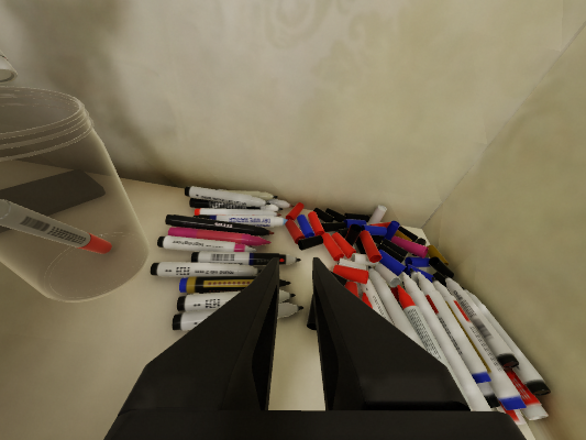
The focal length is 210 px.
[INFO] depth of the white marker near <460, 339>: 0.22 m
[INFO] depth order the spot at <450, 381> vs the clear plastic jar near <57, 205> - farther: The clear plastic jar near <57, 205>
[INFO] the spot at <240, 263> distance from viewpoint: 0.27 m
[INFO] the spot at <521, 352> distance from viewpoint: 0.21 m
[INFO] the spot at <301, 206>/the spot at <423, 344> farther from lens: The spot at <301, 206>
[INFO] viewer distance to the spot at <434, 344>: 0.21 m
